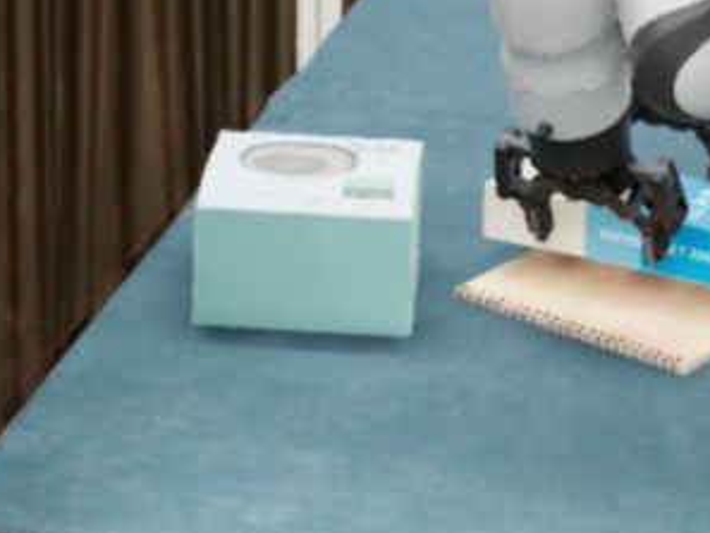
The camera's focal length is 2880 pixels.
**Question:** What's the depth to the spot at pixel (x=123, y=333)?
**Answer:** Approx. 2.16 m

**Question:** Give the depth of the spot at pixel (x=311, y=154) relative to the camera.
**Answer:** Approx. 2.24 m

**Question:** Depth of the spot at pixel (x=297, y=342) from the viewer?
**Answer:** Approx. 2.15 m

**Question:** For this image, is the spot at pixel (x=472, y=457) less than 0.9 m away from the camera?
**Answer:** No

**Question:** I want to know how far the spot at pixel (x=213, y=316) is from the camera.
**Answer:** Approx. 2.17 m

